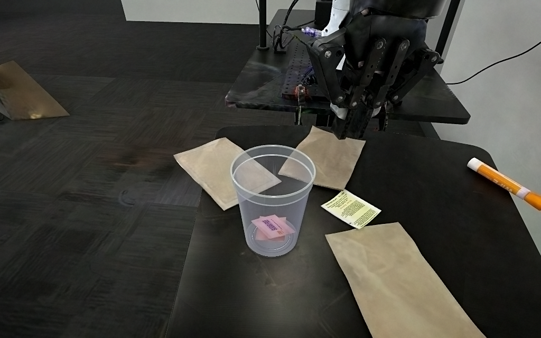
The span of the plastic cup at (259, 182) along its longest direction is 5.2 inches.
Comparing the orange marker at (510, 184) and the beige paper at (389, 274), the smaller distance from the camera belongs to the beige paper.
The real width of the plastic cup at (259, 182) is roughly 3.1 inches.
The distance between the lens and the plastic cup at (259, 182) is 15.5 inches.
